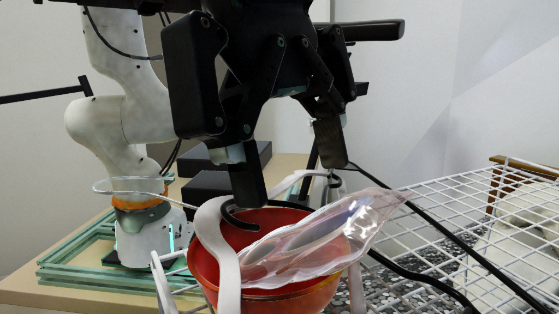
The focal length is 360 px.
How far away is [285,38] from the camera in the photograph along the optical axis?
21.9 centimetres

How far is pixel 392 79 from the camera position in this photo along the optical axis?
1751 mm

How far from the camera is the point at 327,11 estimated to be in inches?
73.78

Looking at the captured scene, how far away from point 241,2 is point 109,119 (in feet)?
2.04

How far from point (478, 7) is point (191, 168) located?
1303mm

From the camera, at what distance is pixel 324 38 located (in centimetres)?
25.3

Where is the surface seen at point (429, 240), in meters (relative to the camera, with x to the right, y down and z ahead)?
(0.728, 0.406, 1.724)

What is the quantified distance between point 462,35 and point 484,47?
0.10m

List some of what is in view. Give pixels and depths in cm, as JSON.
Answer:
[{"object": "white plastic hanger", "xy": [206, 223], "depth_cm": 28.6}, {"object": "black hanger", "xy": [473, 253], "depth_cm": 32.3}, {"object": "wire shelf", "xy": [547, 219], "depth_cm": 39.9}]

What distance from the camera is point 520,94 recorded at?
4.214 feet

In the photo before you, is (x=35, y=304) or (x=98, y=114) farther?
(x=35, y=304)

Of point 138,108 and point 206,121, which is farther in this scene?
point 138,108

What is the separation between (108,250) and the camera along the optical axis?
3.292 ft

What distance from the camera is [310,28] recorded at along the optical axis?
0.24 metres

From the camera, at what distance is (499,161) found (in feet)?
4.11

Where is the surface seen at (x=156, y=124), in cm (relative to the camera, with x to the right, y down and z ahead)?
(-25.4, -6.9, 73.9)

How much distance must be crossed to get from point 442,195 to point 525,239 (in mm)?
854

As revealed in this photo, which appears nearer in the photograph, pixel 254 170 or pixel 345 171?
pixel 254 170
